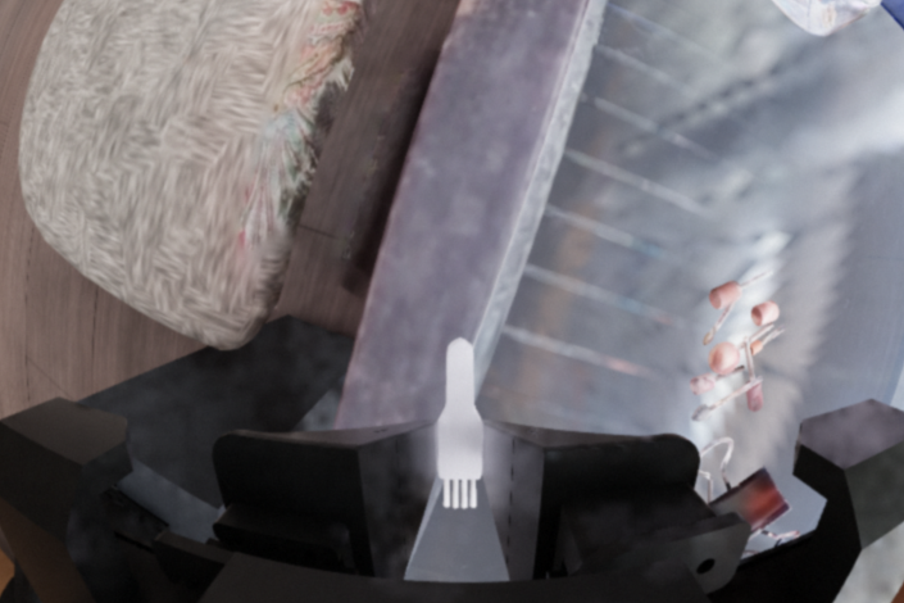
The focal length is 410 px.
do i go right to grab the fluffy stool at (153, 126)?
no
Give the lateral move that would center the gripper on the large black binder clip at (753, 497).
For the fingers to line up with the large black binder clip at (753, 497), the hand should shift 15.6 cm to the right.
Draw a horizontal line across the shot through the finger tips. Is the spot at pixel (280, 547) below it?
Yes.
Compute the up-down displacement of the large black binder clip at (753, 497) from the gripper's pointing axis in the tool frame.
In tool coordinates, the vertical delta from the gripper's pointing axis to the large black binder clip at (753, 497) is 7.1 cm down.
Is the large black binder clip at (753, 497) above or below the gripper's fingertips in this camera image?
The large black binder clip at (753, 497) appears below the gripper's fingertips in the camera image.
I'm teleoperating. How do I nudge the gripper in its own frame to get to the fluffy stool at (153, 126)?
The fingertips will meet the fluffy stool at (153, 126) after a gripper-frame move of 24.6 cm to the left, 16.2 cm up and 11.9 cm forward.
